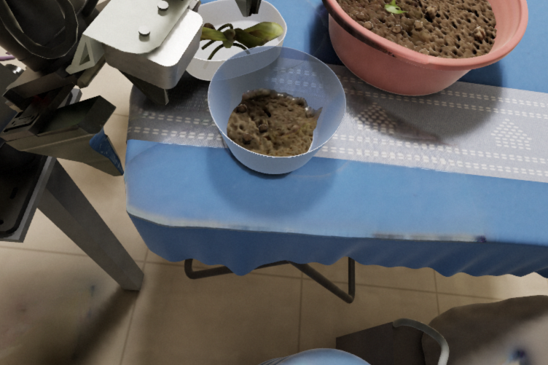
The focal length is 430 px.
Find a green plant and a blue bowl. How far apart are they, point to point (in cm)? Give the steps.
Green plant: pixel (266, 33), depth ~ 61.6 cm
Blue bowl: pixel (269, 97), depth ~ 62.7 cm
Gap in the image plane ~ 9.3 cm
Depth gap = 62.7 - 61.6 = 1.1 cm
Total distance = sqrt(gap in the image plane**2 + depth gap**2) = sqrt(9.3**2 + 1.1**2) = 9.4 cm
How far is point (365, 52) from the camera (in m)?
0.608
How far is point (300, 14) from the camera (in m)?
0.737
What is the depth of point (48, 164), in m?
0.528
